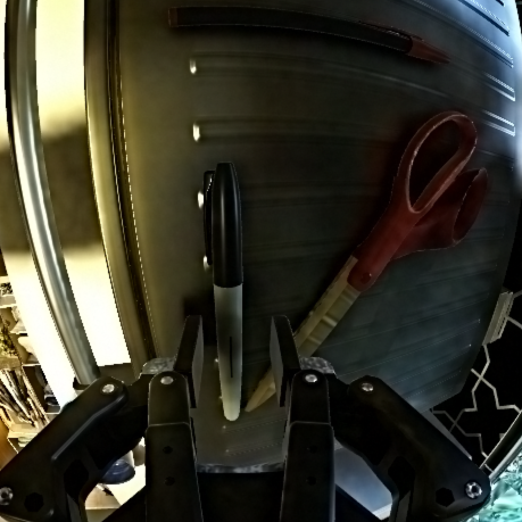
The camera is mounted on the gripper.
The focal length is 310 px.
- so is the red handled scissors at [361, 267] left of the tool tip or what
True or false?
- false
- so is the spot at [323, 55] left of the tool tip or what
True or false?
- false
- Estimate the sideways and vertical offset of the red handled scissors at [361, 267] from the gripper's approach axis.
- right 6.0 cm; up 2.7 cm
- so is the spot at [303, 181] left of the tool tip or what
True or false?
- false
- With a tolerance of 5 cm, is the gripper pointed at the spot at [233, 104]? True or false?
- false
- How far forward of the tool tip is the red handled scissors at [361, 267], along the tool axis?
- 1.5 cm
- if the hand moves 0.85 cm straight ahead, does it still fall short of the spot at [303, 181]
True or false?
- true
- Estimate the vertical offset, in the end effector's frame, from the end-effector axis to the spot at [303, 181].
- up 6.6 cm
